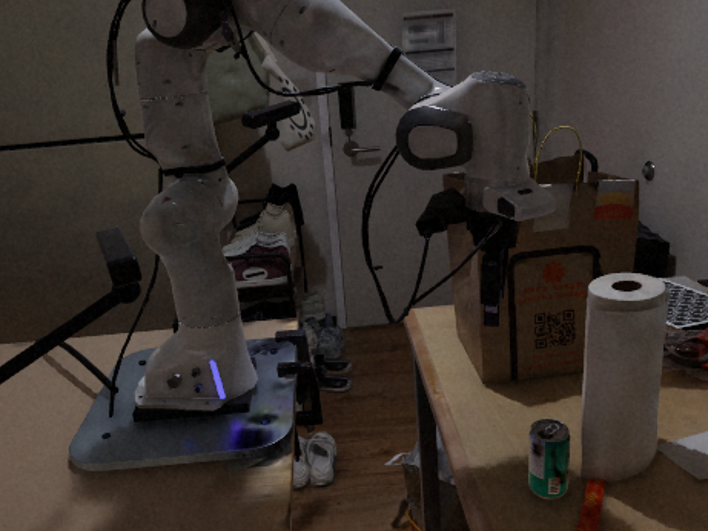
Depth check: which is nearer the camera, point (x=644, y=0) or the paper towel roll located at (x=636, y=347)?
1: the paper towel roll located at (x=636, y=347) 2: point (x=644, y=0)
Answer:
1
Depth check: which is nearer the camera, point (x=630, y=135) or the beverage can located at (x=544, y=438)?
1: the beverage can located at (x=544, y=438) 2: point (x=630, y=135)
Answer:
1
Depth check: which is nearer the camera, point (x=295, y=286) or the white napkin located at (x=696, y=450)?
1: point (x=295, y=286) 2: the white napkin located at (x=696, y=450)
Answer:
2
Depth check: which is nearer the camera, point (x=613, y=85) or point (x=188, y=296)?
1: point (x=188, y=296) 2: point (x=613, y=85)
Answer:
1
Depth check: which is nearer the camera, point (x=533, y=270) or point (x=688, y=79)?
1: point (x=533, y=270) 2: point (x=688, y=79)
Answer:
1
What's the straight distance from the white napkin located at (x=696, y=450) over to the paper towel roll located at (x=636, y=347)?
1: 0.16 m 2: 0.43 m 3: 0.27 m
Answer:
3
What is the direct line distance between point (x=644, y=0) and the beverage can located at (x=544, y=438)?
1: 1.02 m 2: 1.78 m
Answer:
2
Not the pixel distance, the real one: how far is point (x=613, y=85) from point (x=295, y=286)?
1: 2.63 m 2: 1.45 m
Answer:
2
